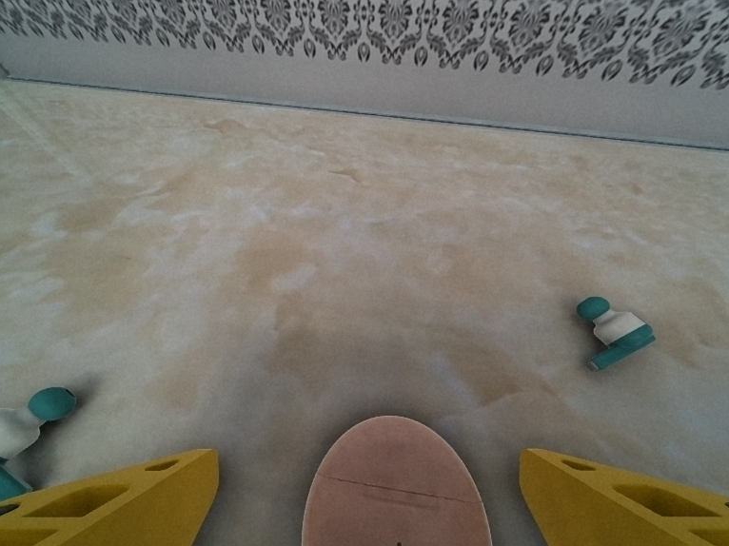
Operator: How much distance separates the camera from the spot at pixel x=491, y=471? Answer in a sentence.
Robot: Its depth is about 81 mm.
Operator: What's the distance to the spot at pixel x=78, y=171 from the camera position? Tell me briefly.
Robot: Roughly 185 mm from the viewpoint.
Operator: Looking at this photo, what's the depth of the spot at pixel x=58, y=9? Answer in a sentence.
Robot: It's roughly 268 mm from the lens.
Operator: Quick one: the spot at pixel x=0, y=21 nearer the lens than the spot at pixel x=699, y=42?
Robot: no
